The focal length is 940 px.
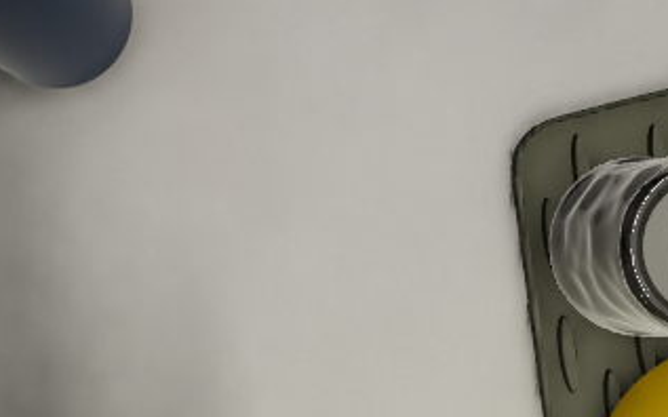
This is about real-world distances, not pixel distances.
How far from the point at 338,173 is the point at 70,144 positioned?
11.6cm

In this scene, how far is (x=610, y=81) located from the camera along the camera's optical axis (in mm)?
407

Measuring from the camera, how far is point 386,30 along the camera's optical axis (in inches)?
15.92

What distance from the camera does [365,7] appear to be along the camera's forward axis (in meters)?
0.40

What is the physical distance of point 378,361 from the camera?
1.310ft

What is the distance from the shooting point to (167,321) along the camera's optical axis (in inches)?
15.63

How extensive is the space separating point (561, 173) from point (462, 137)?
0.04 meters

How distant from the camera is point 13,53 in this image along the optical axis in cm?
32.1

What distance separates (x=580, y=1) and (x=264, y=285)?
0.597ft

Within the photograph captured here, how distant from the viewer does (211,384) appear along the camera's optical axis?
39.7 cm

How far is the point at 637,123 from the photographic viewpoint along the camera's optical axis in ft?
1.33

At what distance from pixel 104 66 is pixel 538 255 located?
0.20 m

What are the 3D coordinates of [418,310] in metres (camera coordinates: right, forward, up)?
(0.035, 0.401, -0.043)

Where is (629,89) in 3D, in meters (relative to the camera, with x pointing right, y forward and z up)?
(0.125, 0.407, 0.051)

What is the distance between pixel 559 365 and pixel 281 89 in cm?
16.5

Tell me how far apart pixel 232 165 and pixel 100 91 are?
6.6 cm

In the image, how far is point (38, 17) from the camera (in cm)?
29.7

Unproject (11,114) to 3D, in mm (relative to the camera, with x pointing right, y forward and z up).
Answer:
(-140, 398, 41)
